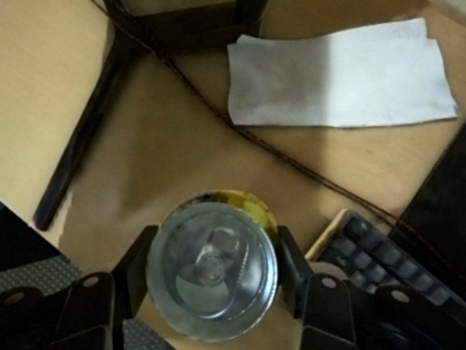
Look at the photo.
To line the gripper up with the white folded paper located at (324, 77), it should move 14 cm to the right and 13 cm up.
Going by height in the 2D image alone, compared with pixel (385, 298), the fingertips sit higher.
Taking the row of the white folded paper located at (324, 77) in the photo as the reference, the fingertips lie below it.
